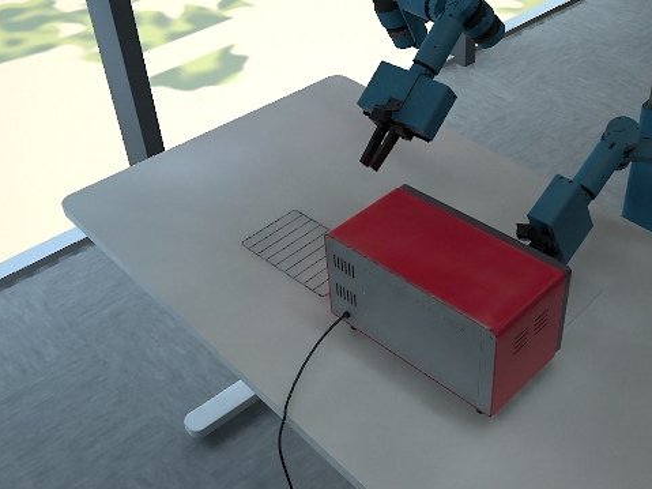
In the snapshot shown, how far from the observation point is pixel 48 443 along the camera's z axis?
2.204 meters

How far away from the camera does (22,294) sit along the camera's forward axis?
2.663m

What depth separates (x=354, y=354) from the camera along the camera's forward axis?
54.08 inches

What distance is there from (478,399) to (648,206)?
78.6cm

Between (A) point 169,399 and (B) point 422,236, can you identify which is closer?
(B) point 422,236

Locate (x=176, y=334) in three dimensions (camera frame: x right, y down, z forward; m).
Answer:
(-0.433, 0.261, 2.476)

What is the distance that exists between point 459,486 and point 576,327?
0.373 metres

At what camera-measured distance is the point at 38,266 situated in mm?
2754

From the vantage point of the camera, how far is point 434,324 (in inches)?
47.42

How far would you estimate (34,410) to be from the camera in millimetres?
2294

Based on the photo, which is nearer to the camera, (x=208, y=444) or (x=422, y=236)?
(x=422, y=236)

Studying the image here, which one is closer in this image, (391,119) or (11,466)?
(391,119)

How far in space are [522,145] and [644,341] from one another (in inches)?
72.97

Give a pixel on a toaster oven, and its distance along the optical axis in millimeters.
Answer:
[432, 296], 1174 millimeters

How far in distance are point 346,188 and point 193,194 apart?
31.4 centimetres

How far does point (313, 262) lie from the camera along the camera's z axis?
1.561m

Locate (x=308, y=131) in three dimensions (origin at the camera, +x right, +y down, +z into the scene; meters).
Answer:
(-0.040, -0.255, 1.914)

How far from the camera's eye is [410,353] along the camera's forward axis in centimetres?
129.2
